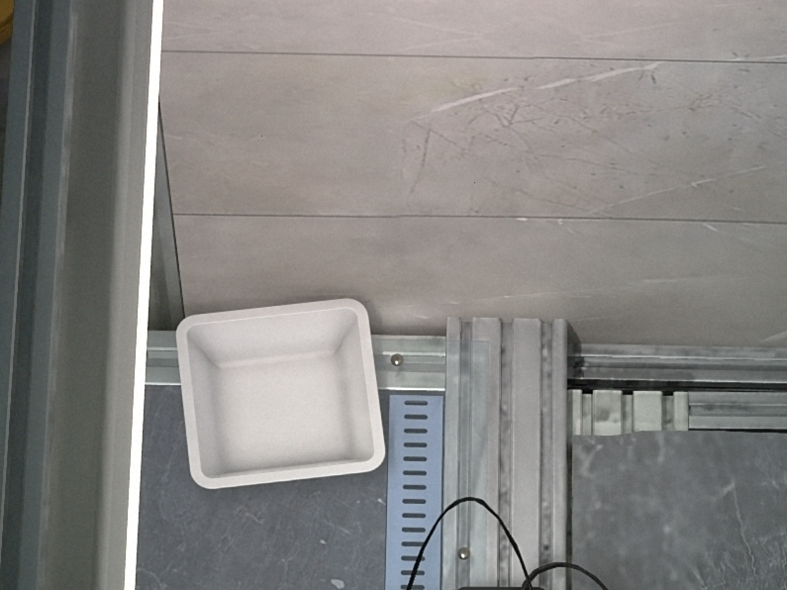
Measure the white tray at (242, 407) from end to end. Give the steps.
Actual span ~ 14.2 cm
Opposite edges: (183, 404), (376, 382)
Span in pixels = sqrt((376 - 183)**2 + (404 - 382)**2) = 194 px
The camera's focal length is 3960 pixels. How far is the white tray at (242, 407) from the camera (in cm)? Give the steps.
Distance from the camera = focal length * actual span / span in pixels = 3960 * 14.2 / 194 = 289.9 cm
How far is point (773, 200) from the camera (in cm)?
274.4
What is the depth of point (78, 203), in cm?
198.6
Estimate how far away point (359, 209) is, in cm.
277.8
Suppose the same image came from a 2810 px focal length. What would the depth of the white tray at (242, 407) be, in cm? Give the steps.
Distance from the camera = focal length * actual span / span in pixels = 2810 * 14.2 / 194 = 205.7 cm
